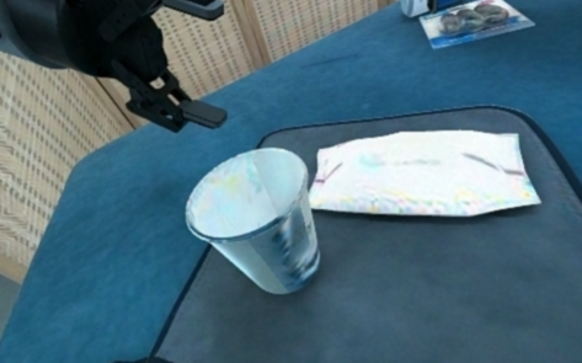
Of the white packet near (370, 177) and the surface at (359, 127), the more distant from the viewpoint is the surface at (359, 127).
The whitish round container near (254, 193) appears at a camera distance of 214 millimeters.
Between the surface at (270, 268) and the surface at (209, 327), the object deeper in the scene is the surface at (209, 327).
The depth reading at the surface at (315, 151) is 323 millimeters.
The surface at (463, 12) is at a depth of 469 millimeters.
